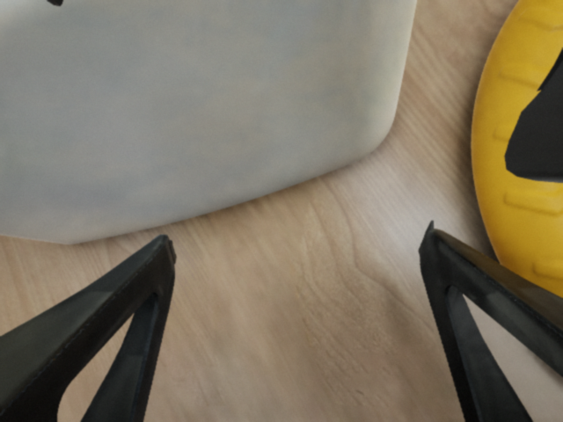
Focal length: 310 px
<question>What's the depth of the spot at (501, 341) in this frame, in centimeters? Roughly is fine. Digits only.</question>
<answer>15</answer>
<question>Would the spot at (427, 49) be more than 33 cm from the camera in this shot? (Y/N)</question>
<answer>N</answer>
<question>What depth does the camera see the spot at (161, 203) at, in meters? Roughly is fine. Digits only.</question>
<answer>0.16</answer>
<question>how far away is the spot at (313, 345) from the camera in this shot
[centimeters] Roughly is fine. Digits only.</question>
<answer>17</answer>
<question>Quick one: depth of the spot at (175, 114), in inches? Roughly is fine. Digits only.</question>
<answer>4</answer>
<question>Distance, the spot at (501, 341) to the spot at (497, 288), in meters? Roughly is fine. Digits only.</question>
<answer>0.10</answer>
